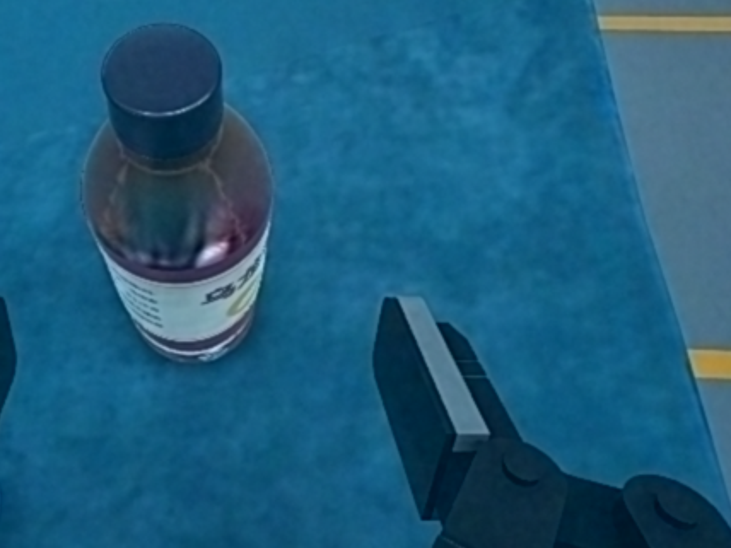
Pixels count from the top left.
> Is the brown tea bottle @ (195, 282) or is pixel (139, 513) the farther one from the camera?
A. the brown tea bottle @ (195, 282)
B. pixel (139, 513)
B
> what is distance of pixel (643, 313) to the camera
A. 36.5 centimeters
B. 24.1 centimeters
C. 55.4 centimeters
A
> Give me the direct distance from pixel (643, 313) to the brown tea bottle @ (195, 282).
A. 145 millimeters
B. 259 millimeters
B
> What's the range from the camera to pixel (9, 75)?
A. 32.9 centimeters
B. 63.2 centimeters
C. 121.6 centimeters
A
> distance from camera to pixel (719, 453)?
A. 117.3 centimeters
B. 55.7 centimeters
A
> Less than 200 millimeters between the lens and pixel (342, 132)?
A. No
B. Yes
A
